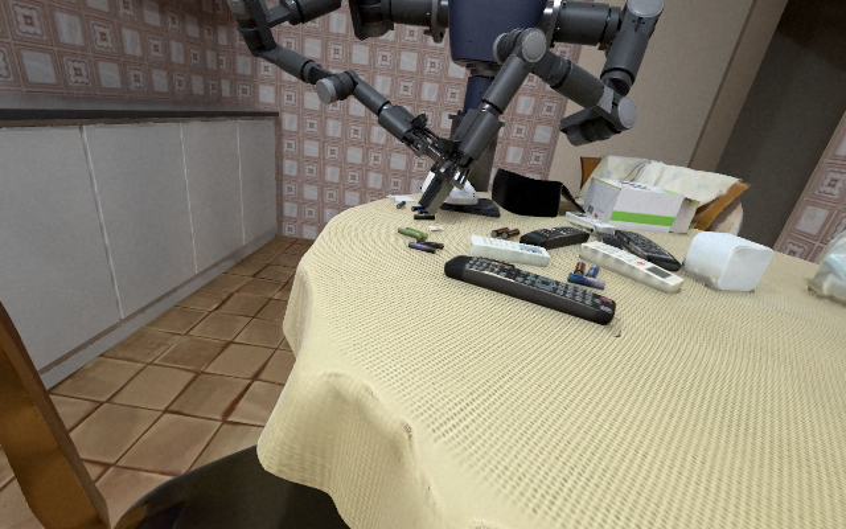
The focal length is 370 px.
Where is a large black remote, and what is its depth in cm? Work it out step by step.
Position in the image: (533, 292)
Endpoints: (448, 260), (614, 312)
Size in pixels = √((614 - 448)² + (312 - 260)²) = 174 px
Real size ≈ 20.6 cm
Distance from the camera = focal length × real size / size in pixels = 370 × 20.6 / 174 = 43.8 cm
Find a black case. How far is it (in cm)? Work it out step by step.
Position in the image: (542, 201)
Endpoints: (491, 187), (582, 208)
Size in pixels = √((582 - 491)² + (208 - 187)²) = 93 px
Real size ≈ 22.9 cm
Distance from the camera = focal length × real size / size in pixels = 370 × 22.9 / 93 = 91.1 cm
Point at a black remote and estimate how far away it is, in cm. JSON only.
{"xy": [561, 234], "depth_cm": 67.6}
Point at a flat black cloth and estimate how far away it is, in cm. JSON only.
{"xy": [487, 205], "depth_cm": 86.9}
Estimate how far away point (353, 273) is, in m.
0.47
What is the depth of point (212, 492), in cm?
54.7
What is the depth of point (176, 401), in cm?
126.5
